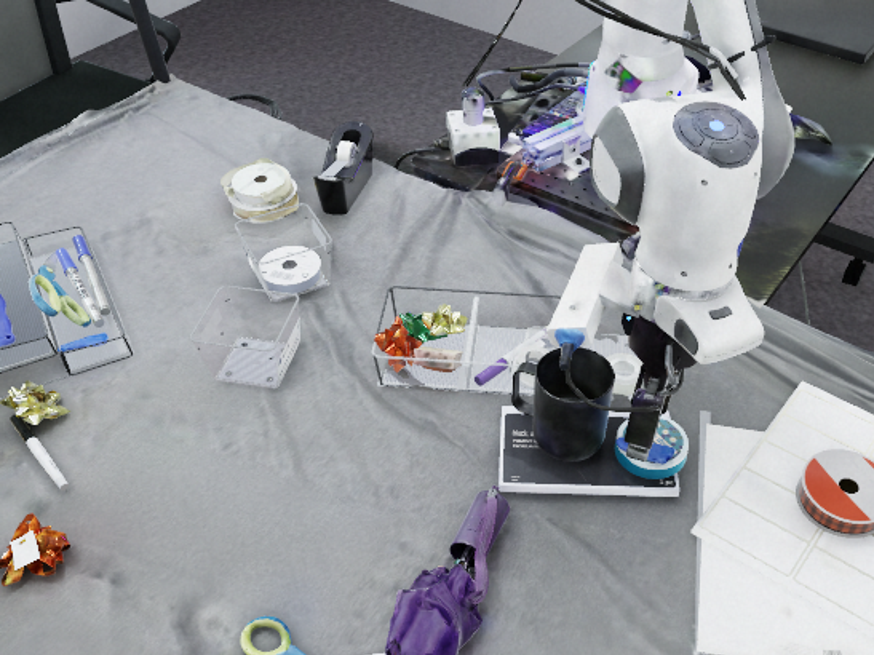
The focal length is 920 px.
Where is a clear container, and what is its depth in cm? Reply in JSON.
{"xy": [262, 234], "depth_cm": 121.5}
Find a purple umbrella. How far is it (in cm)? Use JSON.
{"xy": [438, 636], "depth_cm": 80.6}
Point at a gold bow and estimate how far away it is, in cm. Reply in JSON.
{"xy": [39, 400], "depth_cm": 103.8}
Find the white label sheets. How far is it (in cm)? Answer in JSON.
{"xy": [871, 588], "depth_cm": 90.9}
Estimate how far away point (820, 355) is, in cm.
113.7
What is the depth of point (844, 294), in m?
2.358
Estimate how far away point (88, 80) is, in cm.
212.6
